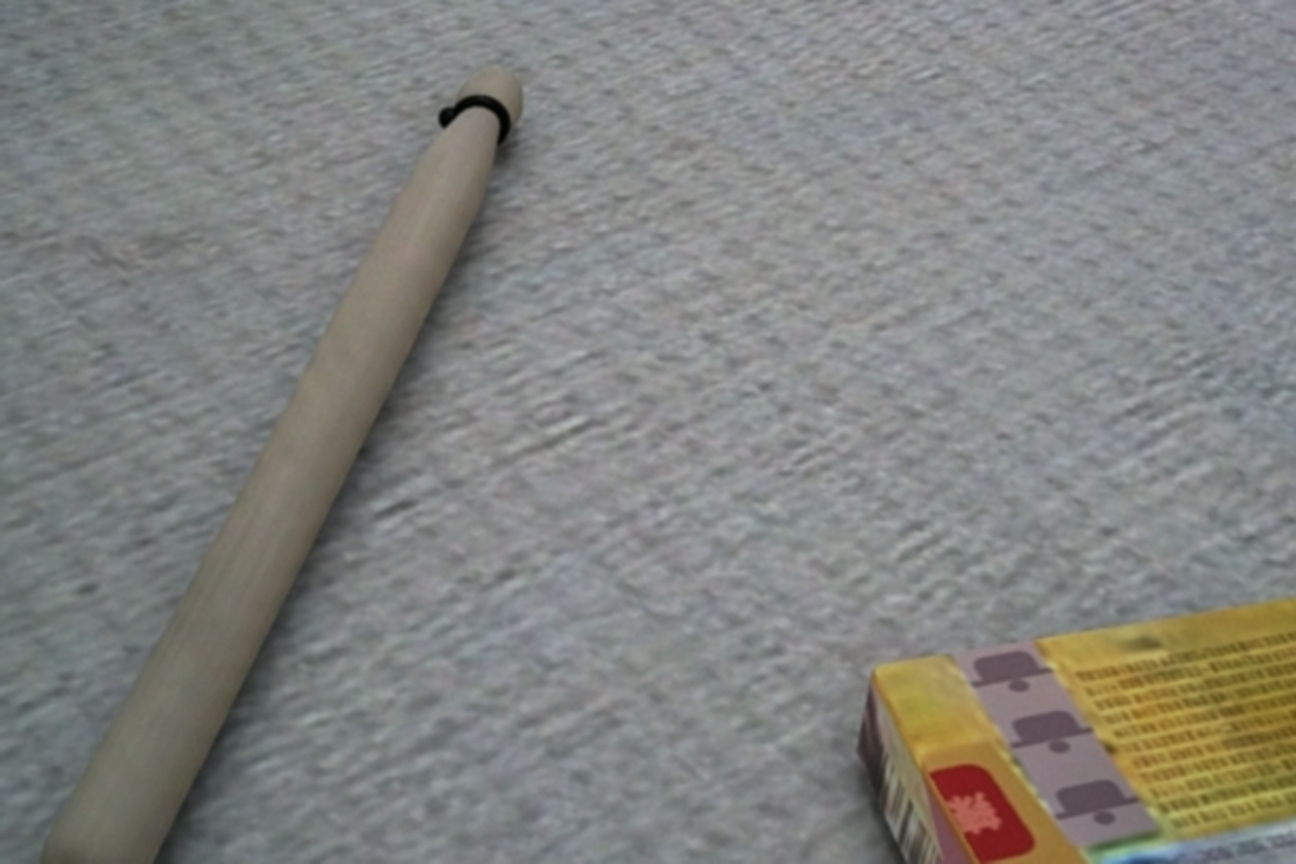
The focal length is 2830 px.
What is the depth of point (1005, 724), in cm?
43.8
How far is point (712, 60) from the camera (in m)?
0.627
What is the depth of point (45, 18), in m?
0.599
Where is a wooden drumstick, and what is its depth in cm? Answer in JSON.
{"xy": [151, 756], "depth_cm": 41.4}
